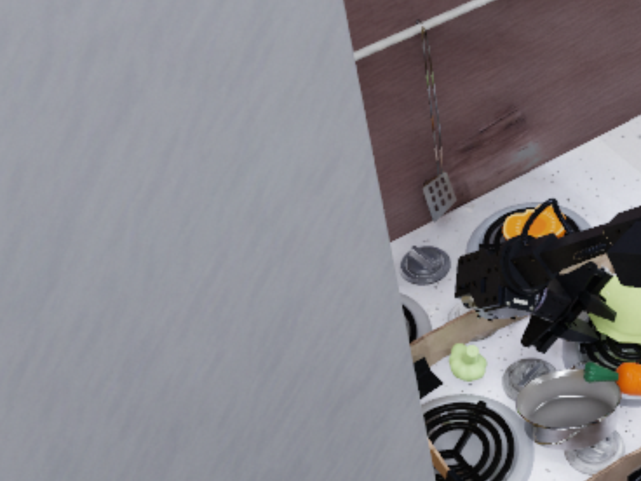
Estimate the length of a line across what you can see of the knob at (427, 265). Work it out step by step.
Real size ≈ 5.4 cm
Edge pixels: (399, 265), (451, 265)
Size in the image = 451 - 399 = 52 px
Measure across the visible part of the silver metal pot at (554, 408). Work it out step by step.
Real size ≈ 9.3 cm
Edge pixels: (522, 425), (621, 392)
Size in the image = √((621 - 522)² + (425 - 392)²) = 104 px
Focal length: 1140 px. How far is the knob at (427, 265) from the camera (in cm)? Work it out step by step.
Depth = focal length × real size / size in the image = 1140 × 5.4 / 52 = 118.4 cm
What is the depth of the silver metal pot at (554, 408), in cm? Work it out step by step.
Depth = focal length × real size / size in the image = 1140 × 9.3 / 104 = 101.9 cm
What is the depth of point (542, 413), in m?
1.047
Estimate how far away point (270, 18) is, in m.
0.495
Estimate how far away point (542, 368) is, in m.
1.078
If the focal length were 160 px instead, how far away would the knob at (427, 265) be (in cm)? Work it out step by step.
Depth = focal length × real size / size in the image = 160 × 5.4 / 52 = 16.6 cm
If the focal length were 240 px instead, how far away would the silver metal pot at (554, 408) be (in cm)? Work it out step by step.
Depth = focal length × real size / size in the image = 240 × 9.3 / 104 = 21.5 cm
